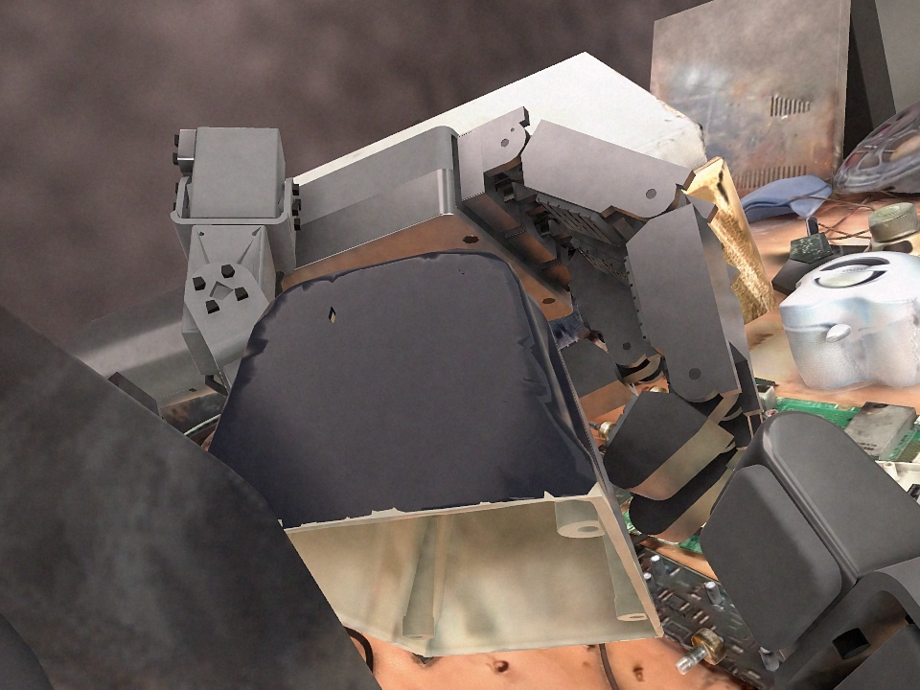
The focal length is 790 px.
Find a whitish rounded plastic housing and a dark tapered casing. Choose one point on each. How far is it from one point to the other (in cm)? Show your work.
Whitish rounded plastic housing: at (838, 300), depth ≈ 52.8 cm
Dark tapered casing: at (445, 379), depth ≈ 12.3 cm
Gap in the image plane ≈ 25.8 cm
Depth gap = 52.8 − 12.3 = 40.5 cm
Total distance = √(gap in the image plane² + depth gap²) = √(25.8² + 40.5²) = 48.0 cm
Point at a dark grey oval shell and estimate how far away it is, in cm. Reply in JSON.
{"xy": [918, 149], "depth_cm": 79.2}
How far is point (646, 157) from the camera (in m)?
0.214
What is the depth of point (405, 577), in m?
0.214
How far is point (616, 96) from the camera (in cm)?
62.1
